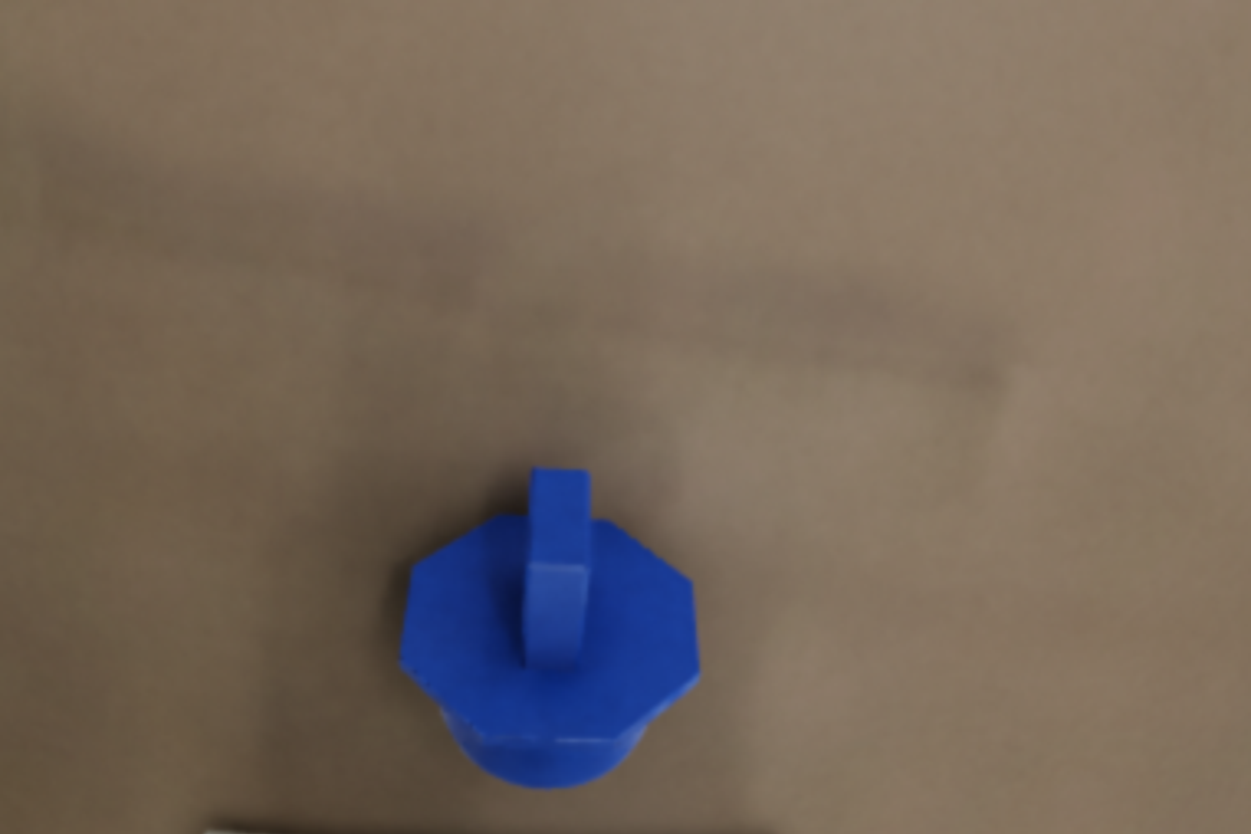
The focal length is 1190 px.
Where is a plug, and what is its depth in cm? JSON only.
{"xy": [615, 632], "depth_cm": 24.3}
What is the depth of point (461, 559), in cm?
25.6
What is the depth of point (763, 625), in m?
0.284
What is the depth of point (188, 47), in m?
0.238
